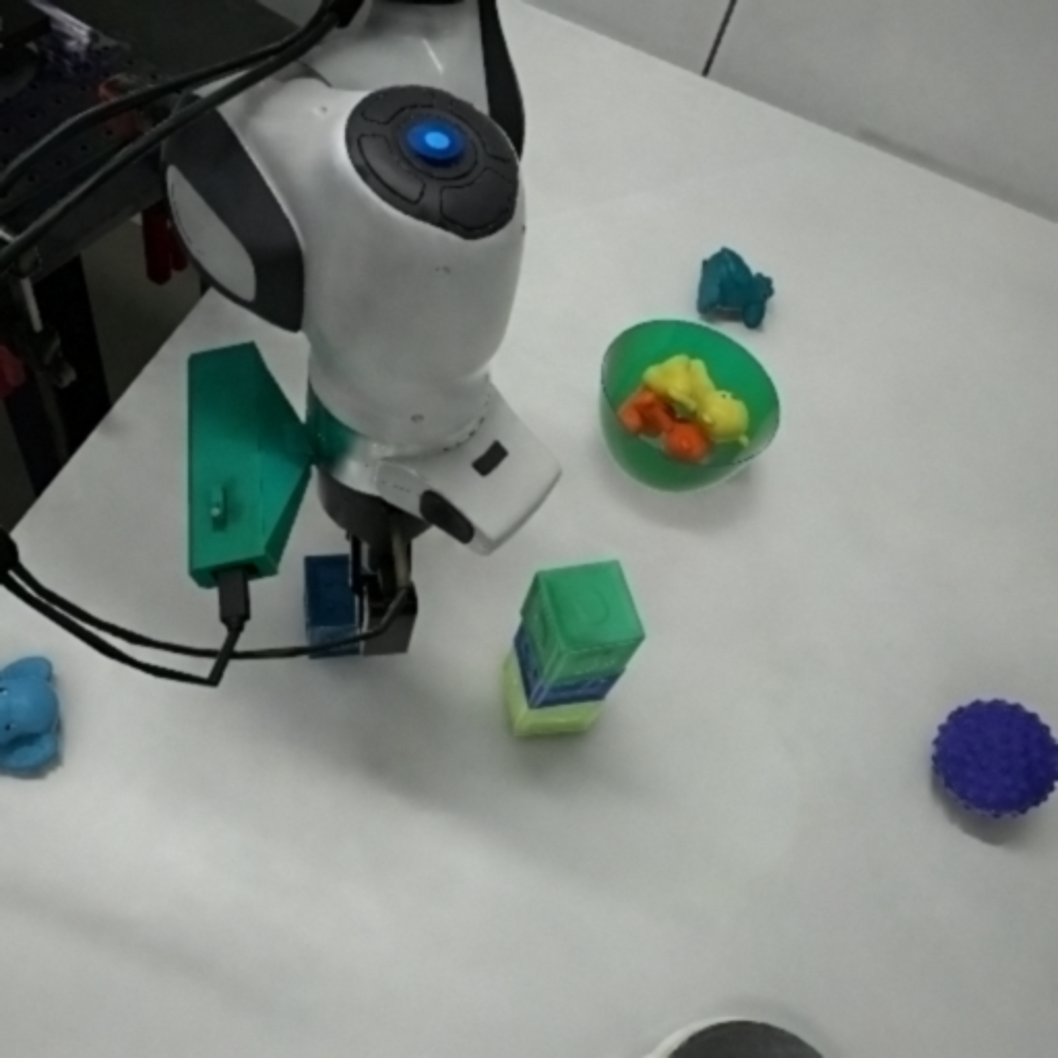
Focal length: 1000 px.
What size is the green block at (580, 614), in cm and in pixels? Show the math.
Actual span ≈ 7.2 cm
Endpoints: (571, 566), (592, 677)
Apparent span = sqrt((592 - 571)^2 + (677 - 566)^2) = 113 px
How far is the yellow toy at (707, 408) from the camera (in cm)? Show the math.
Actual span ≈ 9.7 cm
Endpoints: (663, 364), (745, 446)
Apparent span = sqrt((745 - 663)^2 + (446 - 364)^2) = 116 px
Distance from the camera = focal length * actual span / apparent span = 1000 * 9.7 / 116 = 83.6 cm
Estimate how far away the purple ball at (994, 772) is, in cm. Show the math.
Actual span ≈ 8.4 cm
Endpoints: (994, 698), (994, 817)
Apparent span = 817 - 698 = 119 px
Distance from the camera = focal length * actual span / apparent span = 1000 * 8.4 / 119 = 70.6 cm
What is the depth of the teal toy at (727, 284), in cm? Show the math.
Actual span ≈ 7.0 cm
Endpoints: (700, 276), (769, 297)
Apparent span = sqrt((769 - 700)^2 + (297 - 276)^2) = 72 px
Distance from the camera = focal length * actual span / apparent span = 1000 * 7.0 / 72 = 97.2 cm
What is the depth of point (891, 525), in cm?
89.0
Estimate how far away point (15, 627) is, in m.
0.67
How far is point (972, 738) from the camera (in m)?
0.71
